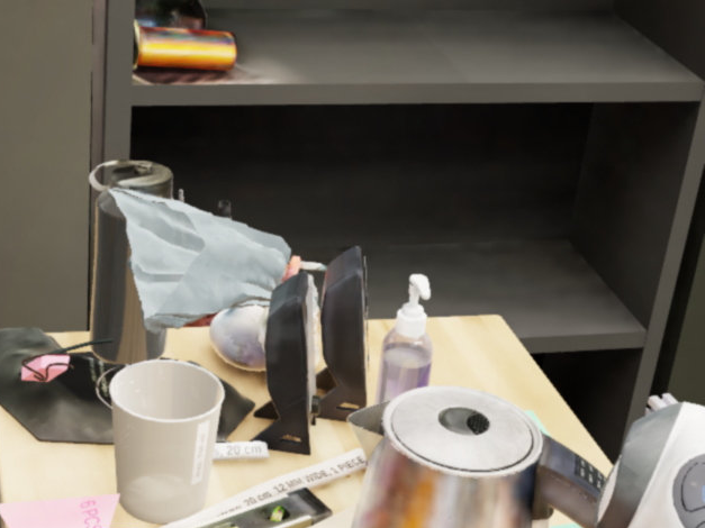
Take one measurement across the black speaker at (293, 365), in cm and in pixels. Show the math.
Physical span ≈ 17.4 cm
Edge pixels: (280, 451), (307, 274)
Span in the image = √((307 − 280)² + (451 − 274)²) = 179 px
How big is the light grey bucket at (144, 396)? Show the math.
Physical span ≈ 14.2 cm
Edge pixels: (153, 360), (185, 517)
Span in the image = √((185 − 153)² + (517 − 360)²) = 160 px
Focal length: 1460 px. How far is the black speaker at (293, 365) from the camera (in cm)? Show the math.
Depth = focal length × physical span / span in the image = 1460 × 17.4 / 179 = 141.9 cm
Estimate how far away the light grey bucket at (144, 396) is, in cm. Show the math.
Depth = focal length × physical span / span in the image = 1460 × 14.2 / 160 = 129.6 cm
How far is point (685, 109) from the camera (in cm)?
223.7
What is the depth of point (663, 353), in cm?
245.3
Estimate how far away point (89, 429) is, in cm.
139.0
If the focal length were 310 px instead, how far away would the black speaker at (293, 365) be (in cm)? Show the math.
Depth = focal length × physical span / span in the image = 310 × 17.4 / 179 = 30.1 cm
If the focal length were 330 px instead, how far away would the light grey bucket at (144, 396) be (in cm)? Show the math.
Depth = focal length × physical span / span in the image = 330 × 14.2 / 160 = 29.3 cm
